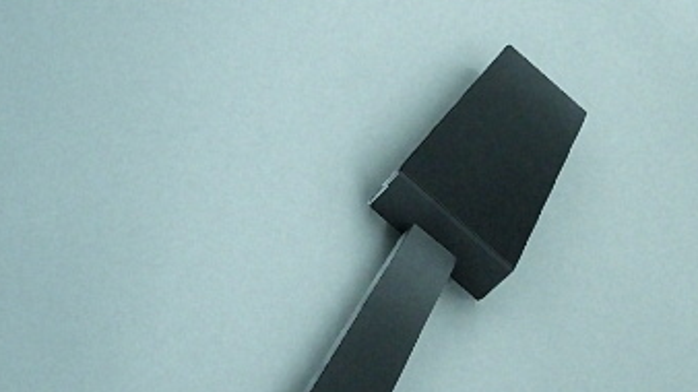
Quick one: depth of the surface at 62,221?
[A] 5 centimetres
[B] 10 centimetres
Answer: B
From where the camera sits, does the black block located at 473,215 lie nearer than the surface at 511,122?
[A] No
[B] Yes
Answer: B
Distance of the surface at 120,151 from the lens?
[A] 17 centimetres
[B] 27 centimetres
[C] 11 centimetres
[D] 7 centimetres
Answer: C
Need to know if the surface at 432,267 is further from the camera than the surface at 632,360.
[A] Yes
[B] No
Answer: B
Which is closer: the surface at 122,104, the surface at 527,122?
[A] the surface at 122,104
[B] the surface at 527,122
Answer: A
